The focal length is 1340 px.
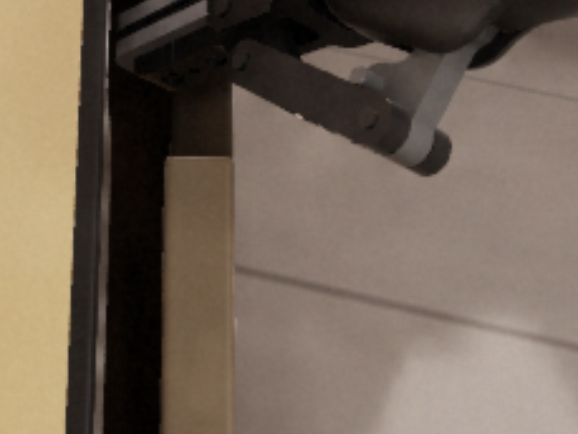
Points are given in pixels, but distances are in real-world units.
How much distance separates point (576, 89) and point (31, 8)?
0.485m

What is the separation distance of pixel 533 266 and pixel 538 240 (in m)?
0.015

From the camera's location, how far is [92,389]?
28.7 cm

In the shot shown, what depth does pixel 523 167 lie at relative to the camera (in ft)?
2.405

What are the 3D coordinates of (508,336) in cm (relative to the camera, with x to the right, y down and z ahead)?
(11.2, 6.2, 69.6)

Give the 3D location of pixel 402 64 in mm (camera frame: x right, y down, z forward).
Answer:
(26, -35, 312)

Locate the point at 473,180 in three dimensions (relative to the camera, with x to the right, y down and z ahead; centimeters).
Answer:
(9.9, -2.0, 72.9)

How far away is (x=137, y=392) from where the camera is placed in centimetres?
45.1

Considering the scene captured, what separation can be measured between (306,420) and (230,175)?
1.153ft

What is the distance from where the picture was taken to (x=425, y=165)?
314mm

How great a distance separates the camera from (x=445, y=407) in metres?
0.680

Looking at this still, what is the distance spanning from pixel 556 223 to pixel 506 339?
2.83 inches

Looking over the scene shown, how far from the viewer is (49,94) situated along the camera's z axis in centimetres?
31.2

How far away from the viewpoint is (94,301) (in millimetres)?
294

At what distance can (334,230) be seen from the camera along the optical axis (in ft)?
2.343

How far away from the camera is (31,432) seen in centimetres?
28.1
